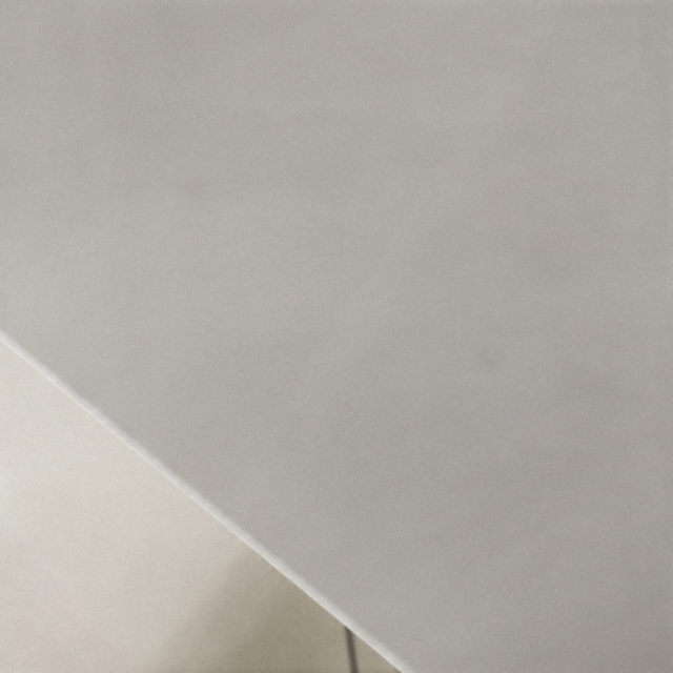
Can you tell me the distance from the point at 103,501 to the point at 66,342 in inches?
29.18

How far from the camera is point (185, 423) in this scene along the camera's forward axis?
8.1cm

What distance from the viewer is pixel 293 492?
8.0 cm

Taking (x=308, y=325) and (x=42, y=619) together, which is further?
(x=42, y=619)

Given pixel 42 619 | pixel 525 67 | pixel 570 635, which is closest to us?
pixel 570 635

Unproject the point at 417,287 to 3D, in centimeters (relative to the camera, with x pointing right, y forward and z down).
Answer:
(1.0, 8.9, -0.6)

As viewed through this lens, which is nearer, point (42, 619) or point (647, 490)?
point (647, 490)

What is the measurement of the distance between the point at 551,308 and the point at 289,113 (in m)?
0.042

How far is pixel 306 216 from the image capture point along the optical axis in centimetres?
9.0

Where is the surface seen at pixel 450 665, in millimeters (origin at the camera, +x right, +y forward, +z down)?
(12, 76, 34)

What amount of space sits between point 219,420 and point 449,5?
6.6 centimetres

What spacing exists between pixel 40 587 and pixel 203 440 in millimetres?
759

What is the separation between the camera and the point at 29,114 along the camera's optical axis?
0.092 metres

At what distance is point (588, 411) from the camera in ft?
0.280

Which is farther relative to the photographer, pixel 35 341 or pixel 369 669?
pixel 369 669

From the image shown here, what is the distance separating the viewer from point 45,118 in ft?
0.301

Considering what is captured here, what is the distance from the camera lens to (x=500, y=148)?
0.096 meters

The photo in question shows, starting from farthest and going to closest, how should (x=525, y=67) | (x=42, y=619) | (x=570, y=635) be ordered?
(x=42, y=619)
(x=525, y=67)
(x=570, y=635)

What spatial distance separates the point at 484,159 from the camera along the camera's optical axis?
95mm

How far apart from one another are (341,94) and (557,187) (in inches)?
1.21

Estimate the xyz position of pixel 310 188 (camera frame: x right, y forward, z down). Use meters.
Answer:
(-0.003, 0.092, -0.019)

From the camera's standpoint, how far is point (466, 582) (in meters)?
0.078

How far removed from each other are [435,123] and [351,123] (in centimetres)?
1.1
